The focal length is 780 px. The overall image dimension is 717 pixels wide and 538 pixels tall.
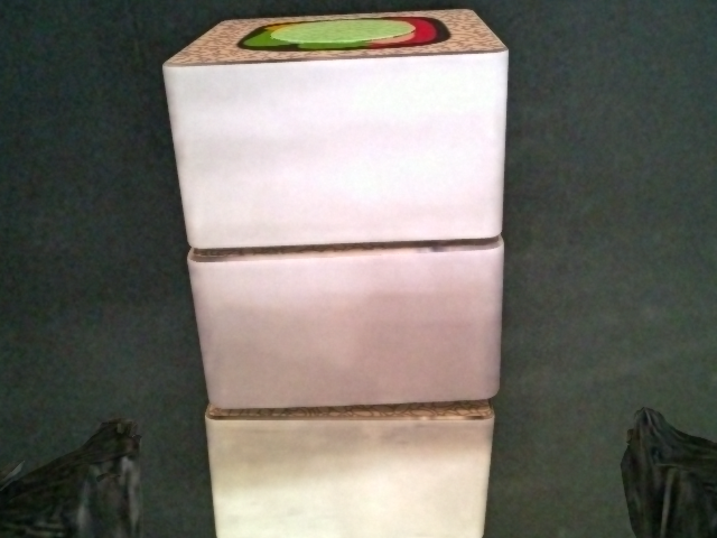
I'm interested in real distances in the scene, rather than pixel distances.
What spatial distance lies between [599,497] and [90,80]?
0.12 m

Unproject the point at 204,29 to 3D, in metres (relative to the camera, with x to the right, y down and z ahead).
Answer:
(-0.023, -0.036, 0.115)

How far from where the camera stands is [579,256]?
131 mm

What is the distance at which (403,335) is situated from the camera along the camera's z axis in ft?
0.31

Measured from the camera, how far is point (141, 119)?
0.397 feet

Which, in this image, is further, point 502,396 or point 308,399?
point 502,396

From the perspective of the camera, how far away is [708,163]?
4.88 inches

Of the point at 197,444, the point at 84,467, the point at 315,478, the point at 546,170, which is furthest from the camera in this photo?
the point at 197,444

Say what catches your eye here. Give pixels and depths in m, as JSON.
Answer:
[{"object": "white block", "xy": [270, 166], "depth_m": 0.085}]

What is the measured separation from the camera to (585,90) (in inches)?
4.69

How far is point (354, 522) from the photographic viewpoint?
106 mm

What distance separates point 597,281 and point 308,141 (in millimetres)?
69

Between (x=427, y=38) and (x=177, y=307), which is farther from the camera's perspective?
(x=177, y=307)

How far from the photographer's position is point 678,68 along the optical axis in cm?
11.8

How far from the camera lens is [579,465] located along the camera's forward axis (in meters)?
0.15

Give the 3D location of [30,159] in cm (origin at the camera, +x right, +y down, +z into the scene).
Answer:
(-5.2, -1.7, 12.4)
